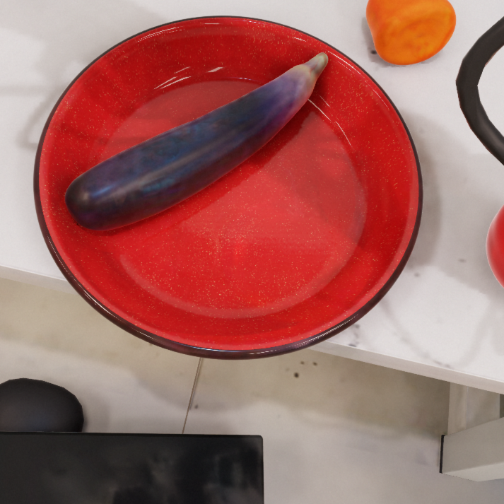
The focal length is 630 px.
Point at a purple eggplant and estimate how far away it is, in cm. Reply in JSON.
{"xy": [117, 185], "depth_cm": 37.7}
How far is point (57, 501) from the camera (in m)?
0.70
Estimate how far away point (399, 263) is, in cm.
37.8
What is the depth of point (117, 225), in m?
0.39
